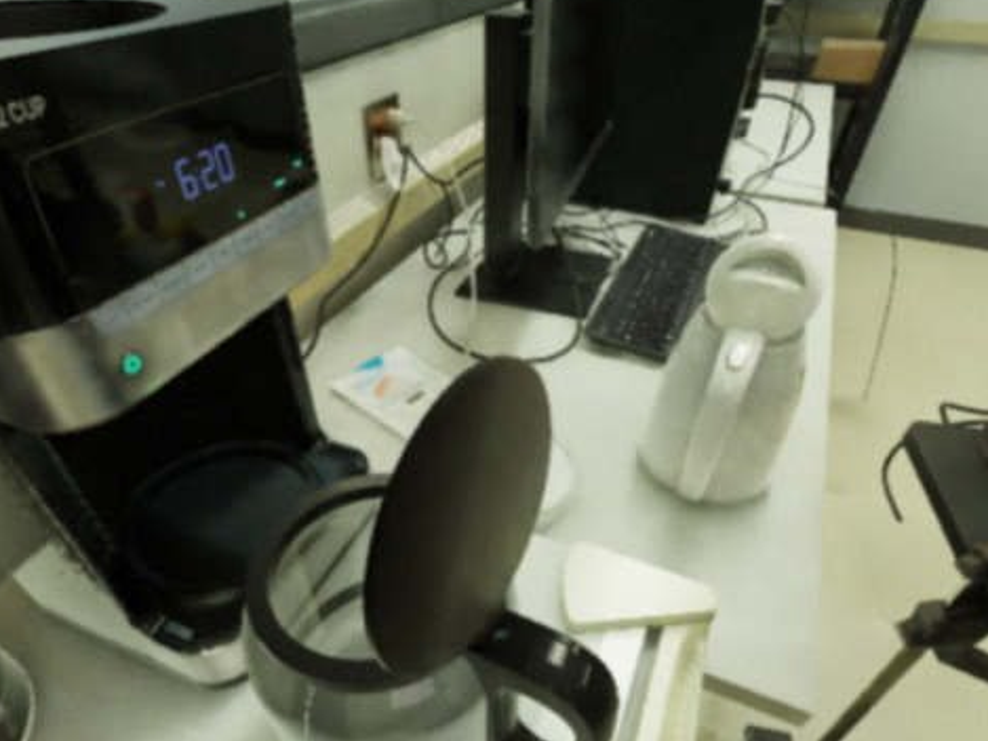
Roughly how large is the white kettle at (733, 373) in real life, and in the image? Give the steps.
Actual size ≈ 28.2 cm
Edges: (692, 498), (781, 233)
Size in pixels = √((781 - 692)² + (498 - 233)²) = 280 px
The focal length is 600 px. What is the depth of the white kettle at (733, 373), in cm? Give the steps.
Depth = focal length · actual size / size in pixels = 600 · 28.2 / 280 = 60.4 cm
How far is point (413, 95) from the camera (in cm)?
108.4
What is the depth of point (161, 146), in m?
0.237
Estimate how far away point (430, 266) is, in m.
1.112
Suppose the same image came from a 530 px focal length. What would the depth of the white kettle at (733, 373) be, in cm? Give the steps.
Depth = focal length · actual size / size in pixels = 530 · 28.2 / 280 = 53.4 cm
